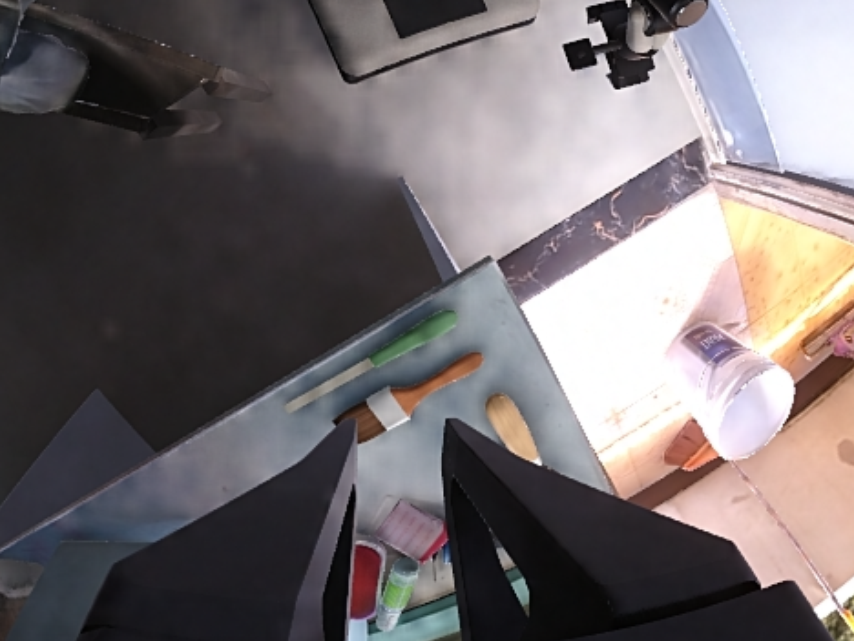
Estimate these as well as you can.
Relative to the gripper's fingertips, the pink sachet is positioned 4.5 centimeters to the right, 32.4 centimeters down and 25.6 centimeters forward.
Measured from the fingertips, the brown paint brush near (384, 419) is 30.5 centimeters away.
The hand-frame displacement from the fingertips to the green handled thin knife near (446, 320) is 5.1 centimeters to the right, 7.5 centimeters down and 25.6 centimeters forward.
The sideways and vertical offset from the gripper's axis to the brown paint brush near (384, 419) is 0.5 centimeters to the right and 16.5 centimeters down.
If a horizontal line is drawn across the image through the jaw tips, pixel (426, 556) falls below it.
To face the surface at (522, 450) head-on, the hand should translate 13.1 centimeters to the right and 19.9 centimeters down.
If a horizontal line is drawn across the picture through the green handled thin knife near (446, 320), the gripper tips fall below it.
